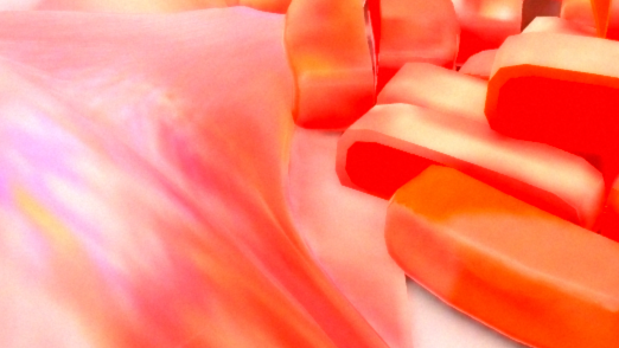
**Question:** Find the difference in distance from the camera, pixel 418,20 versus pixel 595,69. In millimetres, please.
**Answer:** 32 mm

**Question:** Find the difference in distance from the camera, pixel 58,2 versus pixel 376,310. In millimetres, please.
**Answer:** 61 mm

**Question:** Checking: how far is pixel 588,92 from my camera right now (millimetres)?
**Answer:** 177 mm

